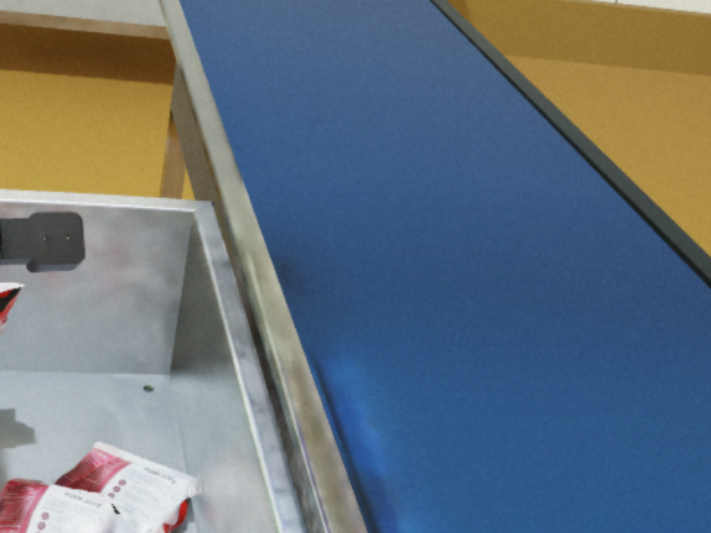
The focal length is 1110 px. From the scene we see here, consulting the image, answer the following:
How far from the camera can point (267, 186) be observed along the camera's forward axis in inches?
47.47

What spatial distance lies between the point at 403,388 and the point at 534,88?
854 millimetres

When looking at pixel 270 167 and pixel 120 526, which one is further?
pixel 270 167

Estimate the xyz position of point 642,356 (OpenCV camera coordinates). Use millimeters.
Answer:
(262, 83, 1052)

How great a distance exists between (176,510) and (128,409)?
208mm

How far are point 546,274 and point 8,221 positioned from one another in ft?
1.79

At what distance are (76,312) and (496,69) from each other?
79.6 cm

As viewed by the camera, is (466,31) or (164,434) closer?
(164,434)

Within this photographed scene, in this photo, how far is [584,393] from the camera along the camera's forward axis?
976 mm

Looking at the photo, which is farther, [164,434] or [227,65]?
[227,65]

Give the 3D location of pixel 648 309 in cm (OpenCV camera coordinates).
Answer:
(28.8, 4.3, 113.6)

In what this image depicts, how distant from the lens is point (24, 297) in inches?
48.48

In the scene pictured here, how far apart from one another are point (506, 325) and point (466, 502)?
26.9 cm

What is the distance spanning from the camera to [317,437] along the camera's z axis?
83.0 cm

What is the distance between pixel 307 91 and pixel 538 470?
2.500 ft

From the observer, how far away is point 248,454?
916mm

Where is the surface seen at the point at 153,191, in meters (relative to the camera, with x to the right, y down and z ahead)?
(-0.545, -0.204, 2.947)

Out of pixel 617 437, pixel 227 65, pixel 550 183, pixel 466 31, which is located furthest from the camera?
pixel 466 31

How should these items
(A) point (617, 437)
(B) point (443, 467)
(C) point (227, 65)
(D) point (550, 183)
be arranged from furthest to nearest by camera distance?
1. (C) point (227, 65)
2. (D) point (550, 183)
3. (A) point (617, 437)
4. (B) point (443, 467)

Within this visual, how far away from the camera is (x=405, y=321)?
3.339 feet

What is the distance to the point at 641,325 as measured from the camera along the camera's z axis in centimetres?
110.4

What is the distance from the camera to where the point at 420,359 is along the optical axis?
96.7 cm

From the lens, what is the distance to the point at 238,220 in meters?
1.10
